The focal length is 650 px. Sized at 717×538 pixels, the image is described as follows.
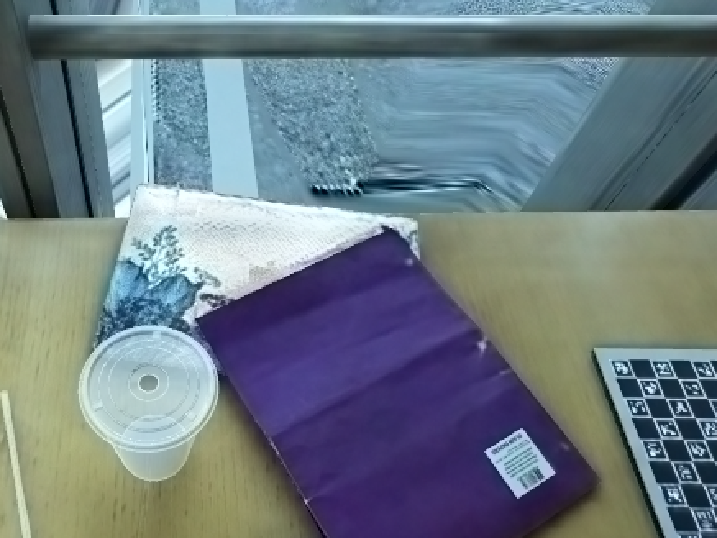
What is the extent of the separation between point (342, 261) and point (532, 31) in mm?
278

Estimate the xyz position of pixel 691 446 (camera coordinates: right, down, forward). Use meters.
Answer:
(0.275, 0.156, 0.645)

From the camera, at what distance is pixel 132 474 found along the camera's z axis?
20.06 inches

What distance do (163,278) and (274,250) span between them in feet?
0.384

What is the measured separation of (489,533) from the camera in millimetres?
548

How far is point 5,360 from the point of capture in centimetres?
53.9

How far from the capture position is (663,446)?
639 millimetres

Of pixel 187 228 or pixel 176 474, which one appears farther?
pixel 187 228

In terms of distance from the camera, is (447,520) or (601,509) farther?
(601,509)

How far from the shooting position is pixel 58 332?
56.8cm

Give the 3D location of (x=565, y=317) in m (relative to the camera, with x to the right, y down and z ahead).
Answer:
(0.192, 0.049, 0.712)

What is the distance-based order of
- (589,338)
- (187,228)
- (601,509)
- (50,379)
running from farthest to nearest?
(589,338), (187,228), (601,509), (50,379)

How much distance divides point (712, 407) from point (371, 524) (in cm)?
34.4

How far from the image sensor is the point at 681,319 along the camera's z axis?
0.743m

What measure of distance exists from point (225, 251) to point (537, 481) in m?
0.342

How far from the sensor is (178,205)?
665 mm

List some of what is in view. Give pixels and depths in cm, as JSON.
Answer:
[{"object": "purple folder", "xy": [366, 420], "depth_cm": 56.8}, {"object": "long thin white strip", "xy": [12, 442], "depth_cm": 49.2}]

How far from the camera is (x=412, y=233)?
0.712 m
